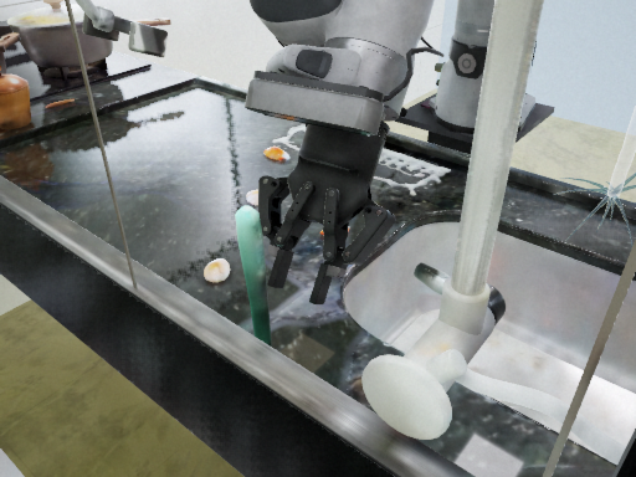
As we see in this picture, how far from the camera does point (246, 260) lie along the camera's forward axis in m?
0.42

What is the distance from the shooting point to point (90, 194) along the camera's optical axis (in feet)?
2.74

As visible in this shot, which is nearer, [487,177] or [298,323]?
[487,177]

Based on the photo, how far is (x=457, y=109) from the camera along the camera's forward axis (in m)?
1.01

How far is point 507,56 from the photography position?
0.744 ft

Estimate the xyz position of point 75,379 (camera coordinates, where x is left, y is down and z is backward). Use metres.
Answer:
(0.786, 0.456, -1.800)

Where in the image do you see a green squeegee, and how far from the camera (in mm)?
(250,244), 409 mm

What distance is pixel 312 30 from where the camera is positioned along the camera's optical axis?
53.5 cm

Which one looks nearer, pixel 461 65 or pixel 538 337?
pixel 538 337

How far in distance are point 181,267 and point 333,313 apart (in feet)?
0.67

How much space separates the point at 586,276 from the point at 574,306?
4.9cm

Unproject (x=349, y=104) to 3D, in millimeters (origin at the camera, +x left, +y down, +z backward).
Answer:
(-24, -103, -430)

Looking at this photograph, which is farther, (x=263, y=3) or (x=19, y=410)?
(x=19, y=410)

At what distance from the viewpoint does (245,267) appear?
1.398 feet

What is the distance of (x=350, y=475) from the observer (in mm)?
338

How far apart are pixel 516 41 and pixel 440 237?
599 mm

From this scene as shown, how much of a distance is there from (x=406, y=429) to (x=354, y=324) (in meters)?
0.30

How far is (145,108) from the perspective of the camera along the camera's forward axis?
112.9 centimetres
